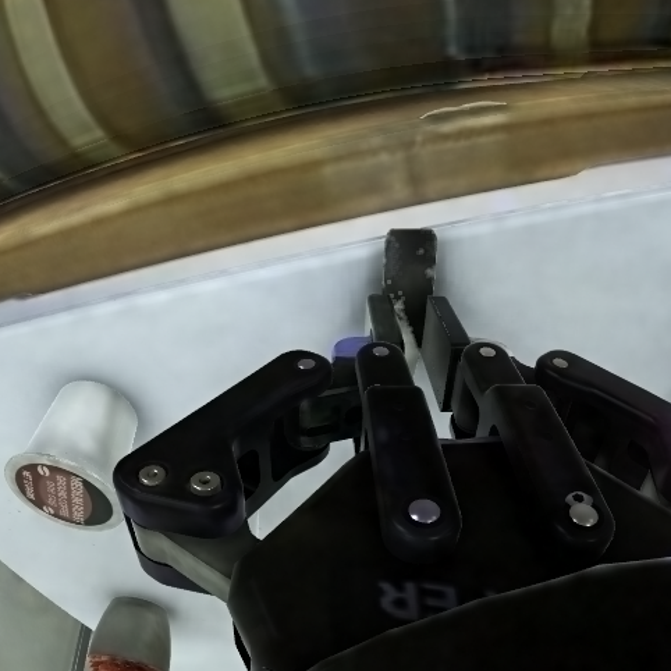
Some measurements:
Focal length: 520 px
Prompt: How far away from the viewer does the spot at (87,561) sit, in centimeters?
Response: about 29.9 centimeters

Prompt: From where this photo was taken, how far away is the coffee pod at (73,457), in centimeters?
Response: about 16.1 centimeters

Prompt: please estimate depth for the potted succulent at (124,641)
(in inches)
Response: about 11.6 inches

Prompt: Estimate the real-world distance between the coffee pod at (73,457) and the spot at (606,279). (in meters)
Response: about 0.200 meters

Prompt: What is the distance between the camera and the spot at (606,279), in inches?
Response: about 6.7 inches

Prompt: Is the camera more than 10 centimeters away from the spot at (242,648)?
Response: no

